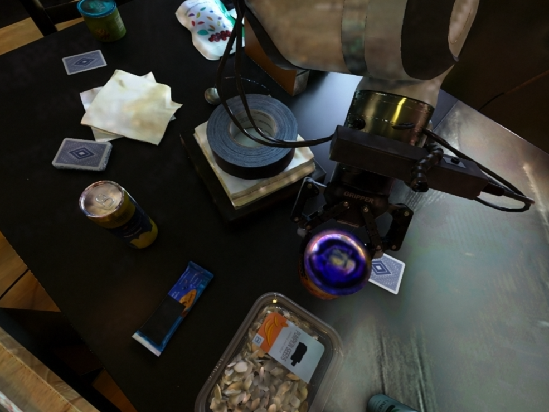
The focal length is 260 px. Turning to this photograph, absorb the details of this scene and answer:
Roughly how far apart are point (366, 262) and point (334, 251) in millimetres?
44

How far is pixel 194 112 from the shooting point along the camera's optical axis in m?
0.597

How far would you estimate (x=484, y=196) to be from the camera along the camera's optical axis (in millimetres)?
574

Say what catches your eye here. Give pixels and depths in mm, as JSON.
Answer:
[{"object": "loose napkins", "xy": [132, 101], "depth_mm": 573}, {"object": "clear plastic container", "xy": [320, 410], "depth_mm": 328}, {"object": "teal-lidded container", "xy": [98, 6], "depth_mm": 623}, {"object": "green can", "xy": [110, 30], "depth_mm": 647}]

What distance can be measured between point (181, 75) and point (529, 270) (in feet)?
2.834

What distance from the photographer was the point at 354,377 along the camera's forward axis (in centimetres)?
40.5

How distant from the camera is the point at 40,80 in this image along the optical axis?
23.36 inches

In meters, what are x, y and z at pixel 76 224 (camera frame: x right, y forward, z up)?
(-0.354, 0.464, -0.033)

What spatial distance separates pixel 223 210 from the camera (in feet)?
1.505

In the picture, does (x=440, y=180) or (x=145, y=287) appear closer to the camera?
(x=440, y=180)

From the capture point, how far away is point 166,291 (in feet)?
1.414

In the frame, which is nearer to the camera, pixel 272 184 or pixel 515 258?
pixel 272 184

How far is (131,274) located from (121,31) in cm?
62.8

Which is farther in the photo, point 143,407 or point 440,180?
point 143,407

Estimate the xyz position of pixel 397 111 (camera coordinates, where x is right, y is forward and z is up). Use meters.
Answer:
(0.123, 0.261, 0.095)

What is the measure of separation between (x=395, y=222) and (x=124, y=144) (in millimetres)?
535

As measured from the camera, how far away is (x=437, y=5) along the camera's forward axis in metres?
0.166

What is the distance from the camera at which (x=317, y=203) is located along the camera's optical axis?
528 millimetres
